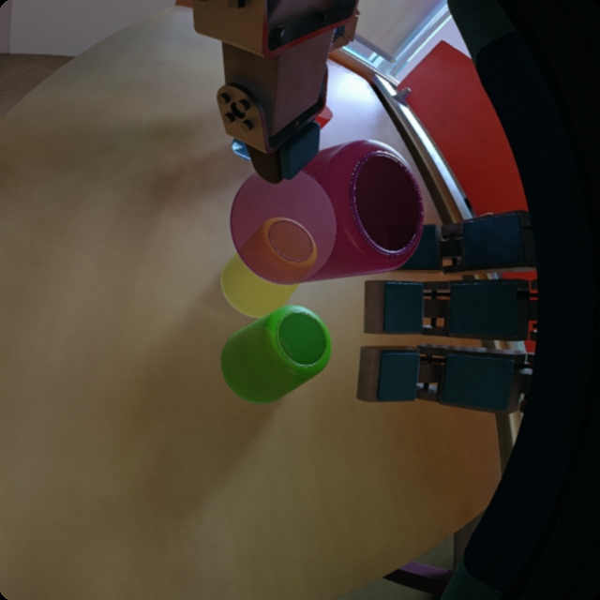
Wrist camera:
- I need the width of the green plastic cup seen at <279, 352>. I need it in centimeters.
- Roughly 6.1 cm.
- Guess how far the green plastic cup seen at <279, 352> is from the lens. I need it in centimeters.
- Roughly 19.4 cm.
